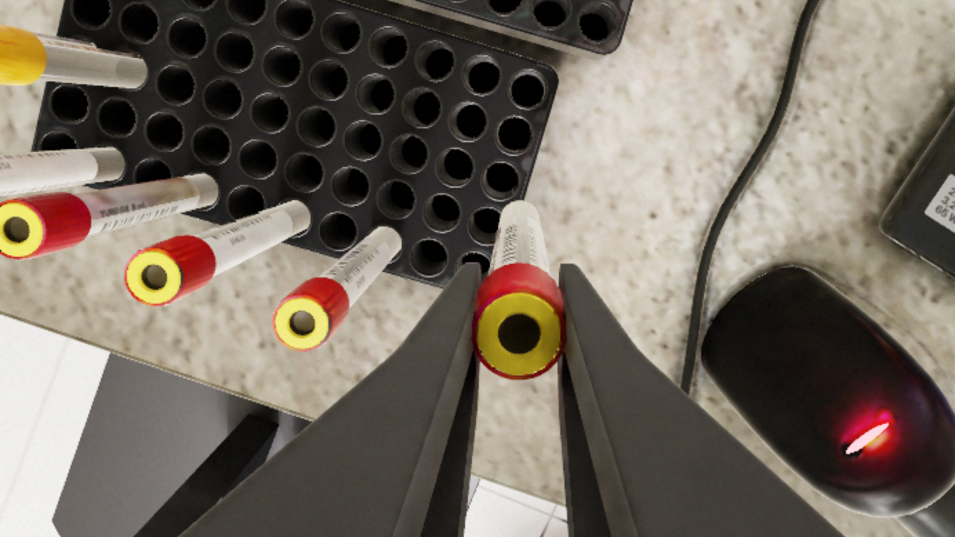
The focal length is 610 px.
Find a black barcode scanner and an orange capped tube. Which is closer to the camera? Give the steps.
Black barcode scanner: at (792, 355), depth ≈ 22.6 cm
Orange capped tube: at (15, 58), depth ≈ 16.6 cm
Compare the depths: 16.6 < 22.6
Answer: orange capped tube
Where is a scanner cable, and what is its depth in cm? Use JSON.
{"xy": [696, 309], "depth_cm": 25.4}
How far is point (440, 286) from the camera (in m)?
0.234
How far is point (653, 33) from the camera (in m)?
0.249
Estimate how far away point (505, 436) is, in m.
0.265
